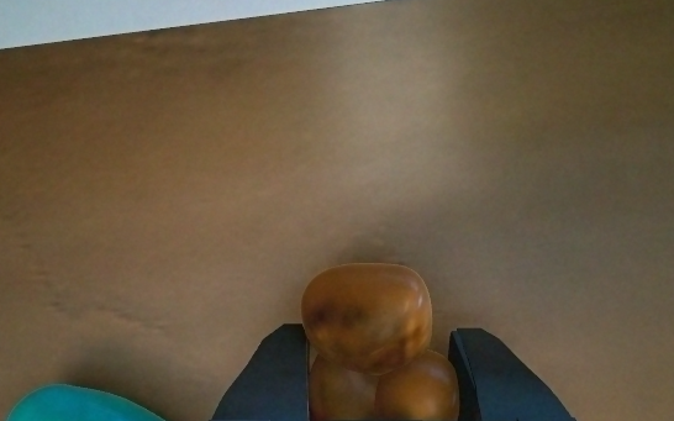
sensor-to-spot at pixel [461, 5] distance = 15.0 cm
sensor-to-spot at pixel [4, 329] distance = 14.8 cm
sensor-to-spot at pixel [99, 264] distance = 14.8 cm
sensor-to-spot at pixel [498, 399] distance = 9.2 cm
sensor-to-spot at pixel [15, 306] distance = 14.8 cm
